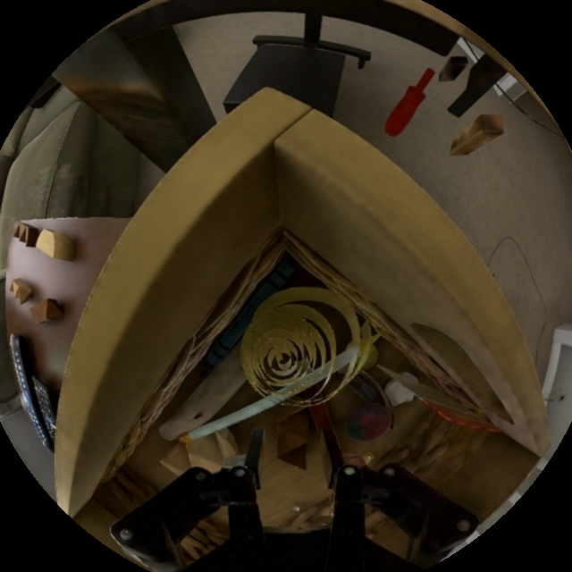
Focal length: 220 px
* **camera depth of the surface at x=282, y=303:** 13 centimeters
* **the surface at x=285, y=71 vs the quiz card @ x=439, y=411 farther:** the surface at x=285, y=71
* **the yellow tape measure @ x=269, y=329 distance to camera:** 11 centimeters
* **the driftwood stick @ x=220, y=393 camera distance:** 12 centimeters
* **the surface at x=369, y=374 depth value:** 13 centimeters
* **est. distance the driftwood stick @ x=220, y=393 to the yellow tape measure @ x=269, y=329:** 6 centimeters
